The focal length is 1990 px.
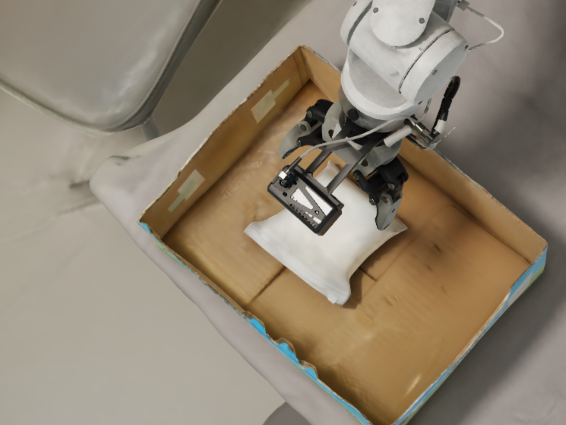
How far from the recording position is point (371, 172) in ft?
6.402

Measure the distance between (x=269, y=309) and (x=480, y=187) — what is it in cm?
27.6

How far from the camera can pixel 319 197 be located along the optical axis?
6.111ft

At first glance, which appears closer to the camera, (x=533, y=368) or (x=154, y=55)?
(x=533, y=368)

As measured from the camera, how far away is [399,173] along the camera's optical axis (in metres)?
1.931

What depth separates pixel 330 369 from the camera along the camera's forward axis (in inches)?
83.01

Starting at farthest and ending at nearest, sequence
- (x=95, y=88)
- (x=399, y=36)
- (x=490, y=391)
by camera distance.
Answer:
(x=95, y=88) → (x=490, y=391) → (x=399, y=36)

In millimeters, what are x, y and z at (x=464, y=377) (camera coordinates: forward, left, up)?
(2096, -192, -174)

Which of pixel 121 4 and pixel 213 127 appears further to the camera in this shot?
pixel 121 4

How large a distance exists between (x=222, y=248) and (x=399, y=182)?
0.292 metres

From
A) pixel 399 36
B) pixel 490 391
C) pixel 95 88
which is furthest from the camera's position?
pixel 95 88

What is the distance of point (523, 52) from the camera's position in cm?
215.8

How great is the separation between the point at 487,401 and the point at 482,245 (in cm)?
16.5

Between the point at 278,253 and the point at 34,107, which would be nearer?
the point at 278,253

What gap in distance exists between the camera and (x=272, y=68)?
7.212 ft

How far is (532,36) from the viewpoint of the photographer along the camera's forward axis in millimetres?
2161

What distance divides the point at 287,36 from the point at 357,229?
25.4 centimetres

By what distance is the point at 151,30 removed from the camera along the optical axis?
2.550 meters

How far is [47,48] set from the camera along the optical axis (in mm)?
2555

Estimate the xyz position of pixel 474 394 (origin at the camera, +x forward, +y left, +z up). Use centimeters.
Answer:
(209.0, -20.2, -19.2)

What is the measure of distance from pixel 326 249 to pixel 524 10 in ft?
1.146

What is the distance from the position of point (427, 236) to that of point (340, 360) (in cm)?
16.3

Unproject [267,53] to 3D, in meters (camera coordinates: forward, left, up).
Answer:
(2.204, 0.018, 0.176)
